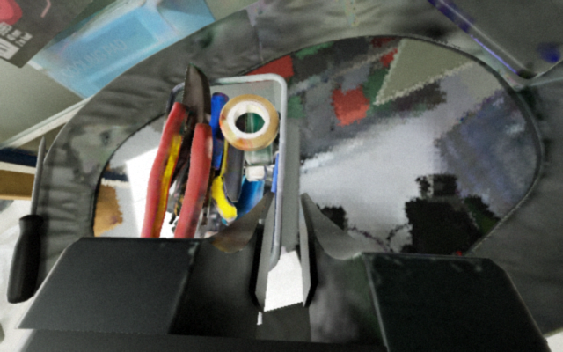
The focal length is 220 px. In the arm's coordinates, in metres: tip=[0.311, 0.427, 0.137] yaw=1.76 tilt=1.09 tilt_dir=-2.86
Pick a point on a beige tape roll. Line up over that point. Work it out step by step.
Beige tape roll: at (232, 132)
Spot straight below the gripper: (300, 199)
Error right in the picture ≈ -0.052 m
Error up in the picture ≈ 0.050 m
Picture right, in the arm's axes = (cos(yaw), sin(yaw)) = (cos(1.76), sin(1.76)) = (-0.188, 0.982)
Picture up, in the arm's axes = (-sin(yaw), cos(yaw)) = (-0.982, -0.188)
Move = error right × picture right + error up × picture up = -0.052 × (-0.188, 0.982) + 0.050 × (-0.982, -0.188) = (-0.039, -0.060) m
Goal = tip + move = (0.311, 0.427) + (-0.039, -0.060) = (0.272, 0.367) m
Length of the move = √((-0.039)² + (-0.060)²) = 0.072 m
Lined up before the move (within 0.02 m)? 0.072 ≥ 0.02, so no
